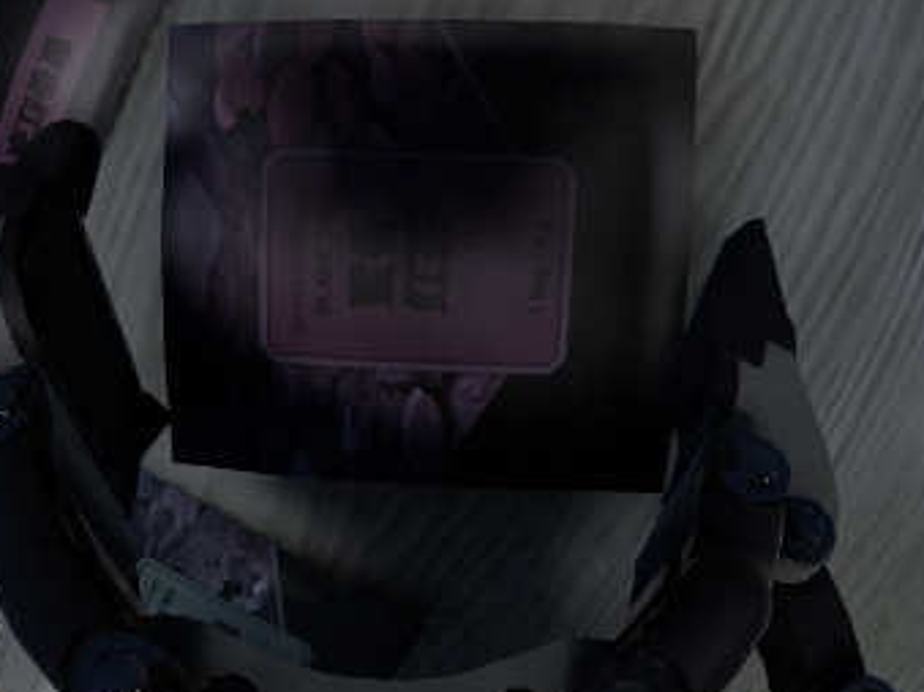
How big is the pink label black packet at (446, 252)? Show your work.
Actual size ≈ 8.9 cm
Endpoints: (160, 244), (689, 259)
Size in the image = √((689 - 160)² + (259 - 244)²) = 529 px
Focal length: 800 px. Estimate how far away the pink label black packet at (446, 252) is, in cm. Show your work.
Distance from the camera = focal length × actual size / size in the image = 800 × 8.9 / 529 = 13.5 cm
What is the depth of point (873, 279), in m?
0.167
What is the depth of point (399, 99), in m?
0.129
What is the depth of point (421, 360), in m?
0.131
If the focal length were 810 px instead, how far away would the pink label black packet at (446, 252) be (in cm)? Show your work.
Distance from the camera = focal length × actual size / size in the image = 810 × 8.9 / 529 = 13.6 cm
